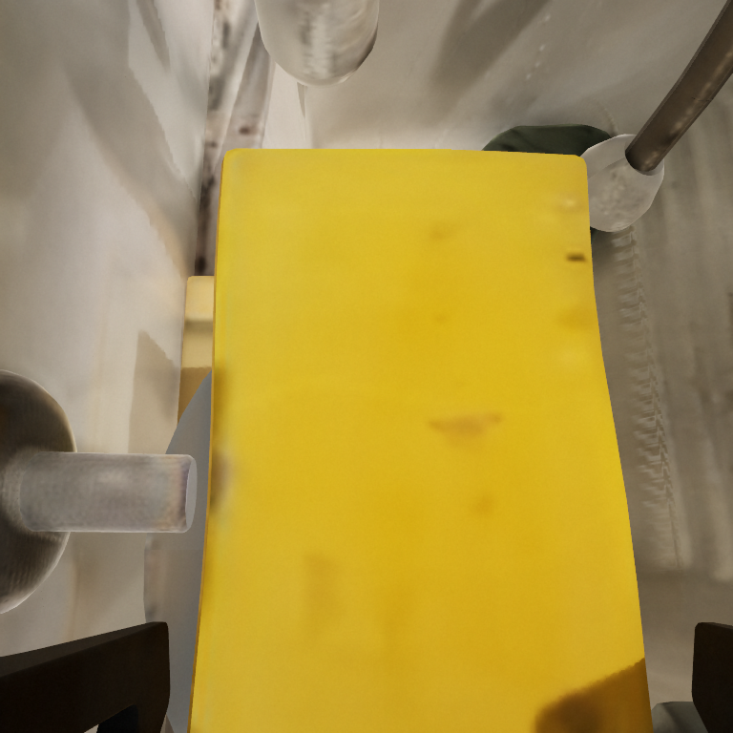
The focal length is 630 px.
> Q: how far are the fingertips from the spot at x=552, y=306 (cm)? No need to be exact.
7
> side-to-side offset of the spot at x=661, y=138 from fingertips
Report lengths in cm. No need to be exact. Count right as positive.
7
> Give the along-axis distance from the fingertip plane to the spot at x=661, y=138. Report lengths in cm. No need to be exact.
8
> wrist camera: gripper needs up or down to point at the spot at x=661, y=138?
up
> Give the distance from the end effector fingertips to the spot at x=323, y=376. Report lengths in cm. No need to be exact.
5
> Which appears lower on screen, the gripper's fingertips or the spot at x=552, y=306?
the gripper's fingertips
